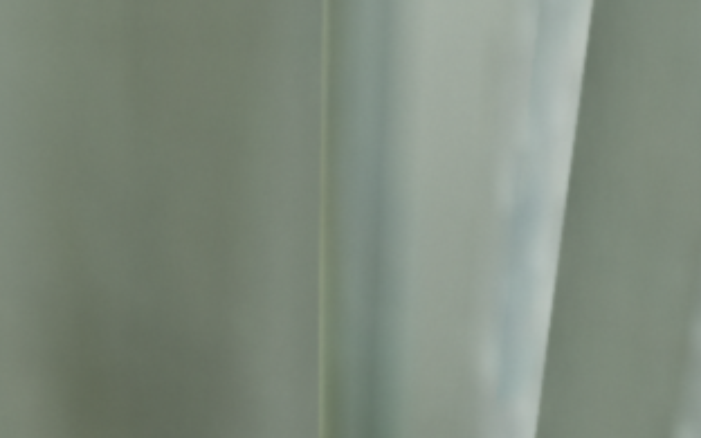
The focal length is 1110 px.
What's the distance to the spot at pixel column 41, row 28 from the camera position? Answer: 19.4 cm.
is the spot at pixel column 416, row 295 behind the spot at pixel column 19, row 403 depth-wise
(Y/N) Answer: N.
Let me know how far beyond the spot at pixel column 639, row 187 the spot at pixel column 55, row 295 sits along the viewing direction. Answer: 7.2 cm.
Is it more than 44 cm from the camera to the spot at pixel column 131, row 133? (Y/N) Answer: N.
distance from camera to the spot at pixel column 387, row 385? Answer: 12.9 cm.
